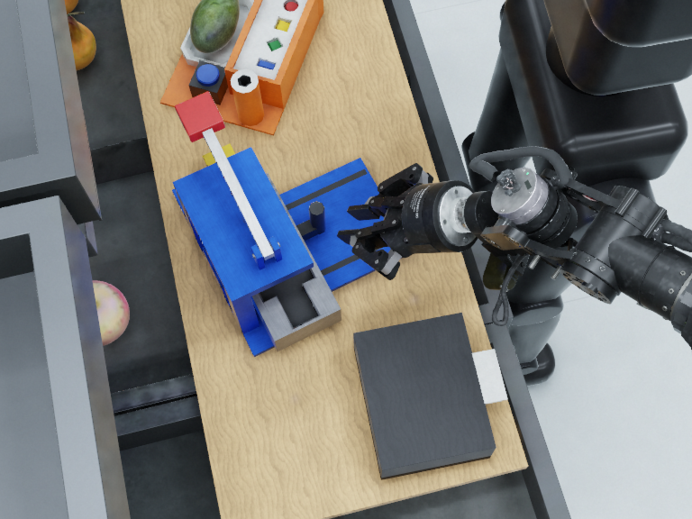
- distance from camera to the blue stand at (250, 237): 1.13 m
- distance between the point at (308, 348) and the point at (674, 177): 1.36 m
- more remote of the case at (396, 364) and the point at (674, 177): The point at (674, 177)
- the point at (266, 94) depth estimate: 1.31 m
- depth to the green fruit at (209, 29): 1.32 m
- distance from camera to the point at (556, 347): 2.13 m
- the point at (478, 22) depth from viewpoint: 2.44 m
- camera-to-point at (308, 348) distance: 1.21 m
